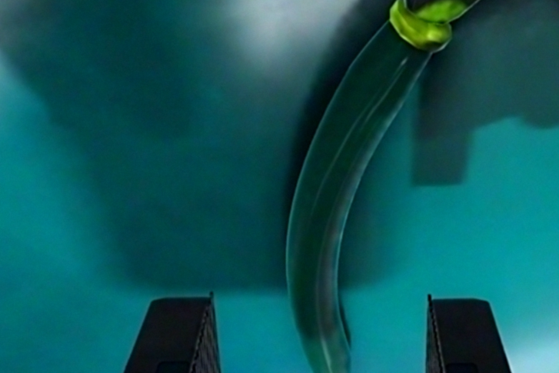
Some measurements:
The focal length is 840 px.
According to the wrist camera, point (x=189, y=19) sits relative to the claw's center line at 0.046 m up.
The distance between the lens and point (x=151, y=125) is 0.133 m.
Looking down the gripper's axis, the fingertips are behind point (x=189, y=19) by 0.012 m.
